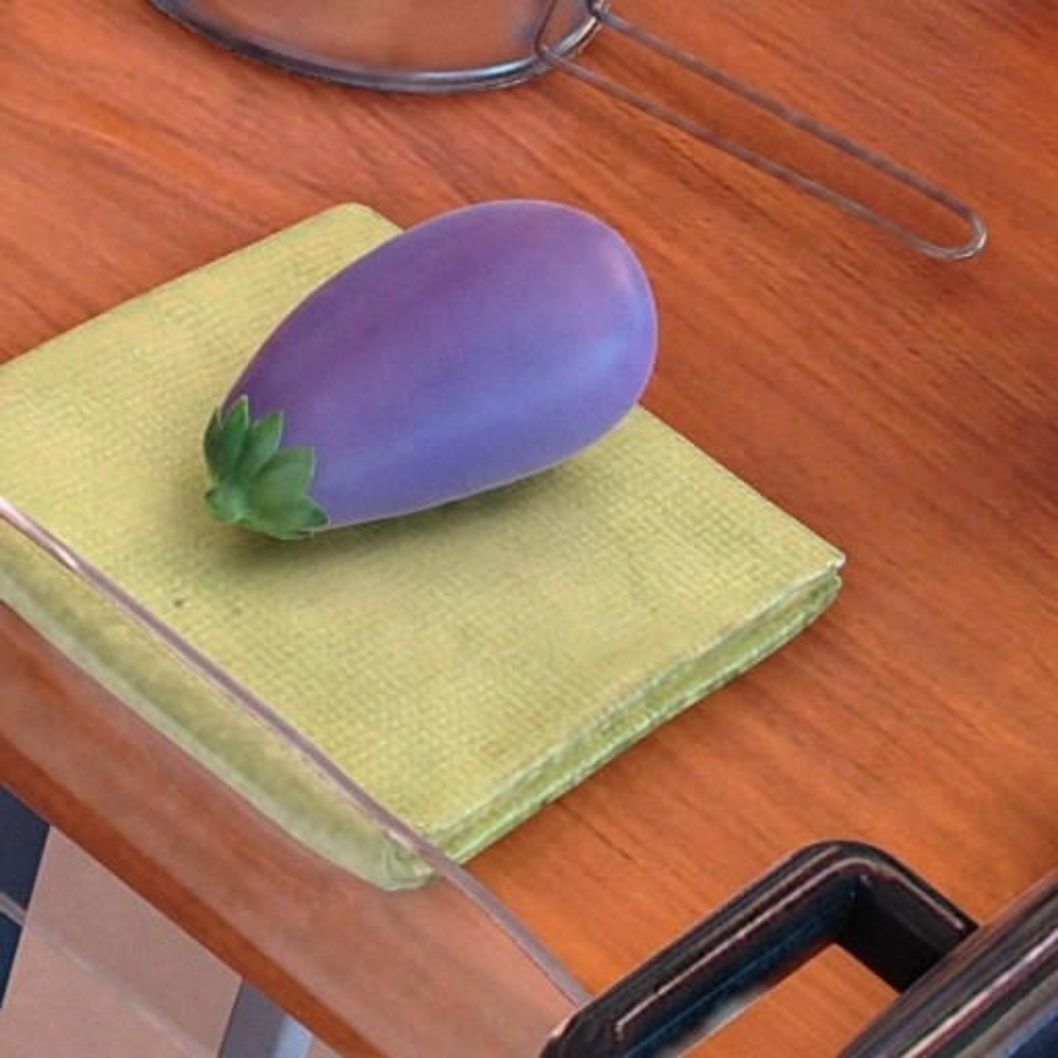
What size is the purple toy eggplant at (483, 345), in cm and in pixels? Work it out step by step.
Real size: about 7.0 cm
Edges: (202, 439), (650, 290)
Apparent size = sqrt((650 - 202)^2 + (439 - 290)^2) = 472 px
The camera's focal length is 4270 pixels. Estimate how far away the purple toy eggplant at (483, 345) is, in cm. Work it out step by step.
Distance from the camera = focal length * real size / apparent size = 4270 * 7.0 / 472 = 63.3 cm
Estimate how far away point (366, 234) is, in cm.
66.3
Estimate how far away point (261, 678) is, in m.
0.583
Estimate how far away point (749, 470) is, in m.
0.658
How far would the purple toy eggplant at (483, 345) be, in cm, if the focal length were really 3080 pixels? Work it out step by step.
Distance from the camera = focal length * real size / apparent size = 3080 * 7.0 / 472 = 45.7 cm
